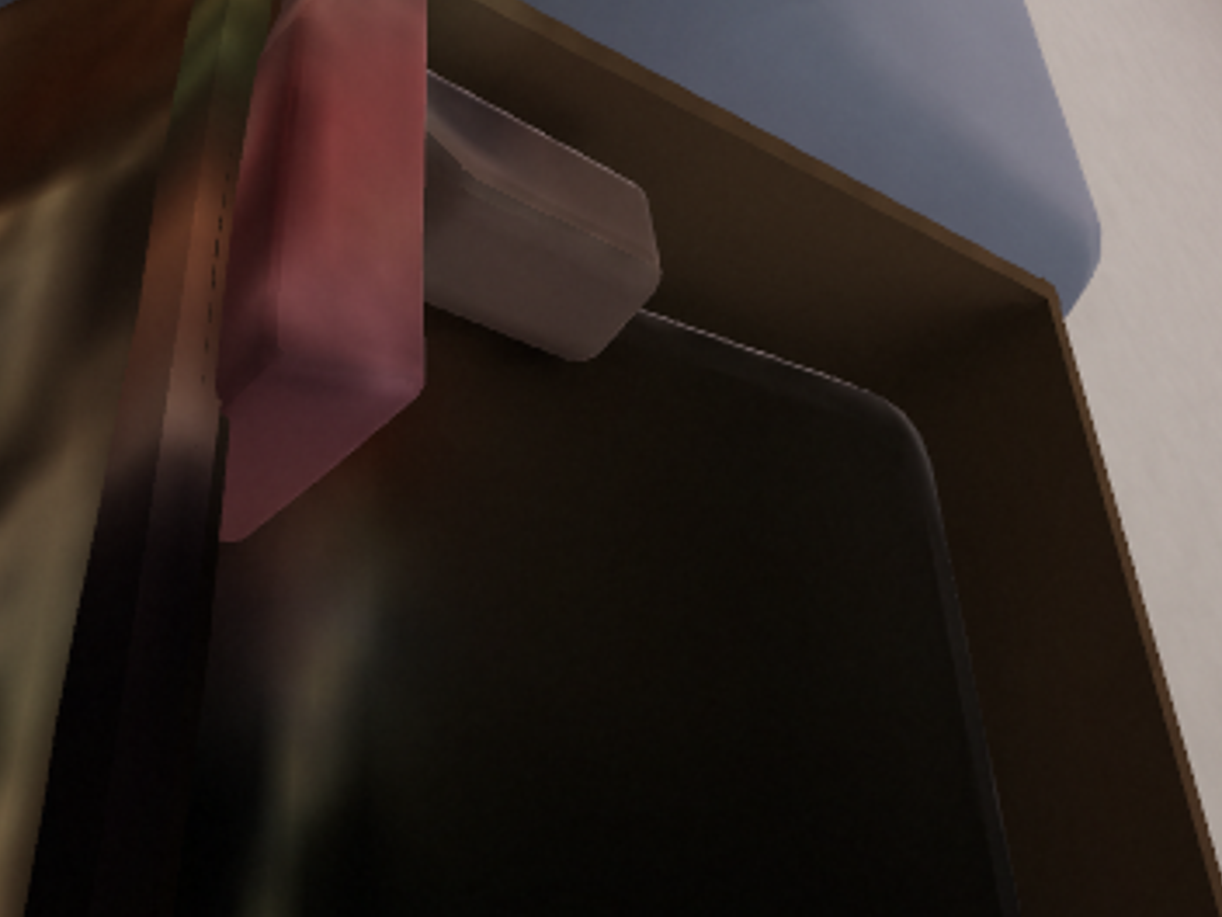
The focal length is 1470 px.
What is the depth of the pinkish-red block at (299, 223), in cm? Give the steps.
Physical size: about 1.8 cm
Edge pixels: (232, 223), (422, 225)
Size in pixels = sqrt((422 - 232)^2 + (225 - 223)^2) = 190 px
Depth = focal length * physical size / size in pixels = 1470 * 1.8 / 190 = 13.9 cm
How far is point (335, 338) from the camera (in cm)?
13.6
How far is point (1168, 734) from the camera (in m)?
0.253
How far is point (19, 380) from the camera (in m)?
0.146
